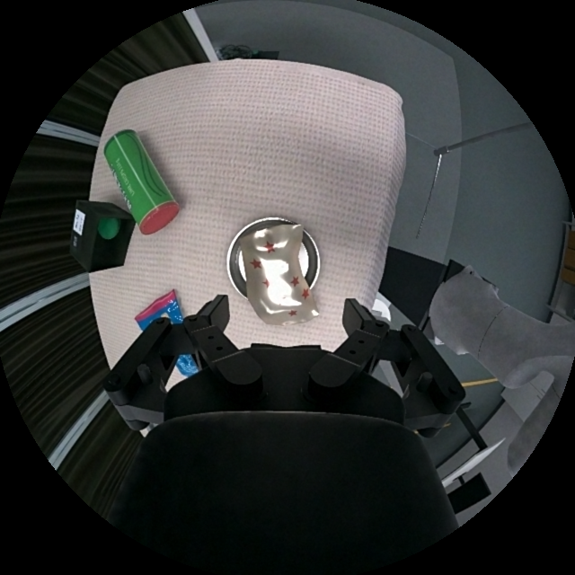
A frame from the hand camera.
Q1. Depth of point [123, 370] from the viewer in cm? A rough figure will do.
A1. Around 6 cm

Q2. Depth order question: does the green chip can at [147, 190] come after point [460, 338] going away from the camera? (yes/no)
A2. No

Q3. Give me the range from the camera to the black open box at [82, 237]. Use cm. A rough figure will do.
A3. Around 21 cm

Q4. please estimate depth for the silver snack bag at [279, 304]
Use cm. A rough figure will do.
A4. Around 29 cm

